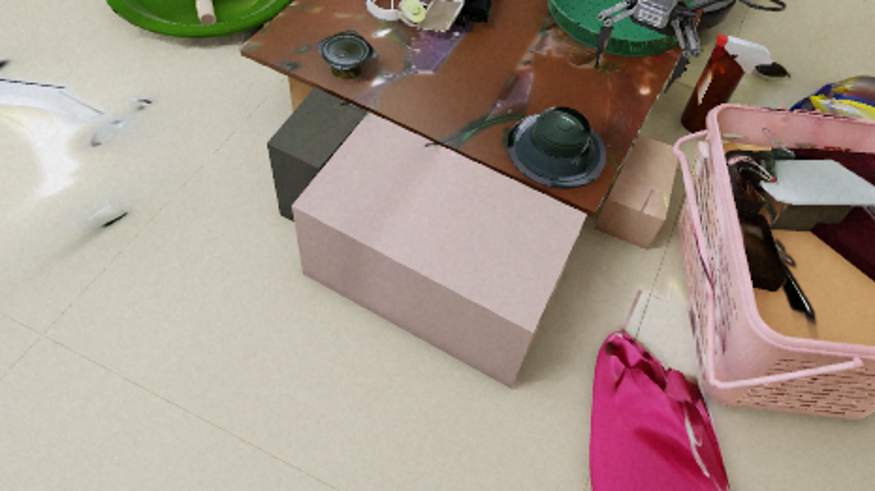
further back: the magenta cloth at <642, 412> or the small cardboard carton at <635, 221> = small cardboard carton
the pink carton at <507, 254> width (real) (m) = 0.377
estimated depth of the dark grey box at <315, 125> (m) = 1.064
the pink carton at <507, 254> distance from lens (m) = 0.953
